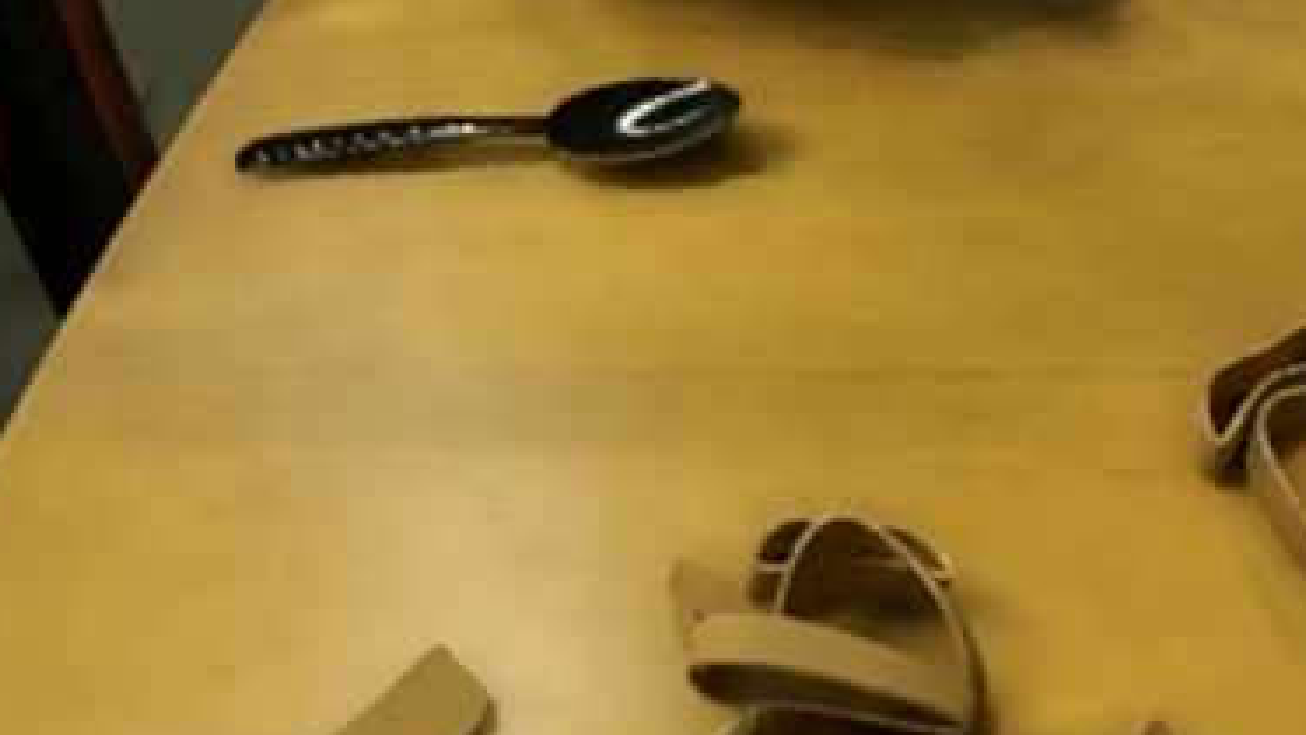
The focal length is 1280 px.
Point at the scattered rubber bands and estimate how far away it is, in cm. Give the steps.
Pixel: (786, 649)
Opposite edges: (689, 654), (969, 687)
Span in the image = √((969 - 689)² + (687 - 654)²) = 282 px
True span ≈ 4.8 cm
Distance = focal length × true span / span in the image = 1280 × 4.8 / 282 = 21.8 cm
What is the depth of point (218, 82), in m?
0.41
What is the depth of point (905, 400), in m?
0.28
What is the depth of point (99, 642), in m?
0.24
